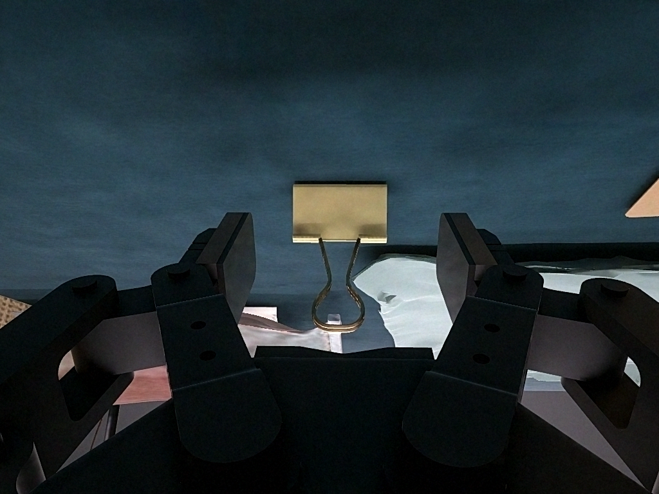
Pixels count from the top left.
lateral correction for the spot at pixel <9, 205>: left
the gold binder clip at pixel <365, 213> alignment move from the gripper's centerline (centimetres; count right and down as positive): 0.7, -0.1
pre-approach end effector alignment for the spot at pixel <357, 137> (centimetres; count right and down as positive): 0.3, -3.0
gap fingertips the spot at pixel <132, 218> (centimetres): 10.4
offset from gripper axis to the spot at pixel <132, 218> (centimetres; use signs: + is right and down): -8.8, 1.4
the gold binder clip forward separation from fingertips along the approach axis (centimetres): 2.4
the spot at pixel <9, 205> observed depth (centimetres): 20.3
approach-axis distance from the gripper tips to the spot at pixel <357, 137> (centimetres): 1.0
